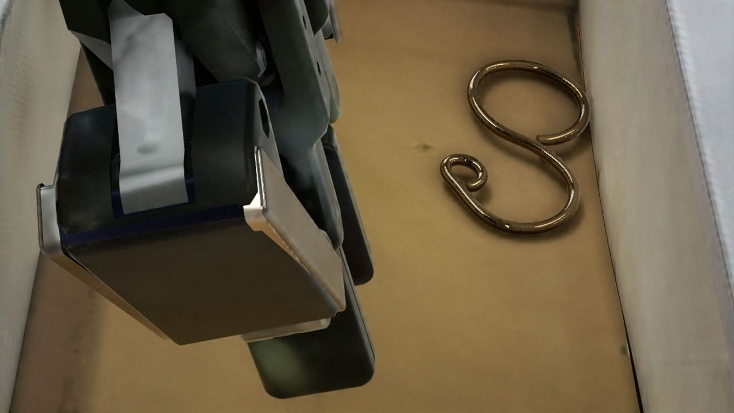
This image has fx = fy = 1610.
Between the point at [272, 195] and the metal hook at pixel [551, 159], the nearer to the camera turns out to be the point at [272, 195].
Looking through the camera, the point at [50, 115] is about 418 millimeters away.
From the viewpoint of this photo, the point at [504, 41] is 500 millimeters away.
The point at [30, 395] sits 372 millimeters from the camera.
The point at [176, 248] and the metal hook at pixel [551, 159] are 259 millimeters apart.
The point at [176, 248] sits 219 millimeters from the camera.
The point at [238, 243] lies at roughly 220 millimeters from the camera.
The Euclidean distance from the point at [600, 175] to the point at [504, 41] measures 60 millimeters.
